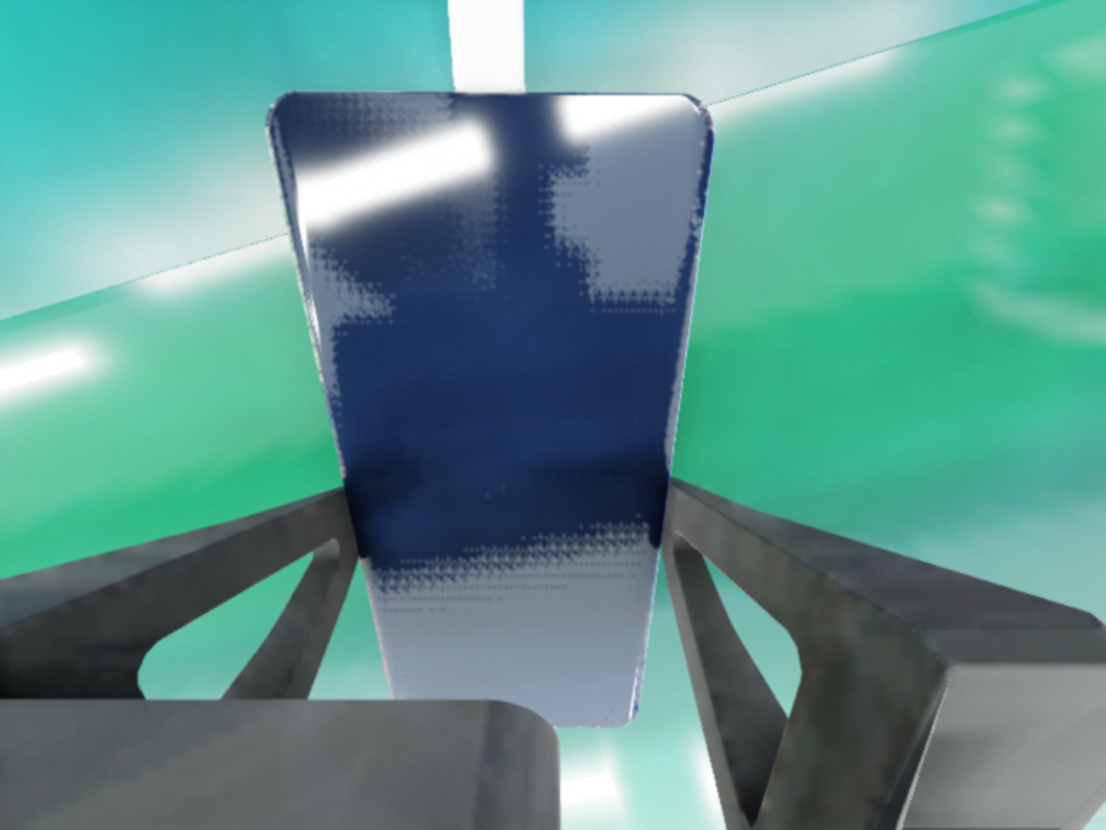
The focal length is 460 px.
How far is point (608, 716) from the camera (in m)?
0.138
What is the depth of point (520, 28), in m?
0.070
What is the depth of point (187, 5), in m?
0.106
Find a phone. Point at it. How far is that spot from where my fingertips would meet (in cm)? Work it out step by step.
Where the fingertips would meet: at (509, 504), depth ≈ 11.6 cm
Phone: at (486, 323), depth ≈ 8.8 cm
Ahead = object depth - fingertip depth = 8.8 - 11.6 = -2.8 cm
Right of the fingertips ≈ -0.2 cm
Down from the fingertips ≈ -3.9 cm
Straight-line distance = √(ahead² + right² + down²) = √((-2.8)² + (-0.2)² + (-3.9)²) = 4.8 cm
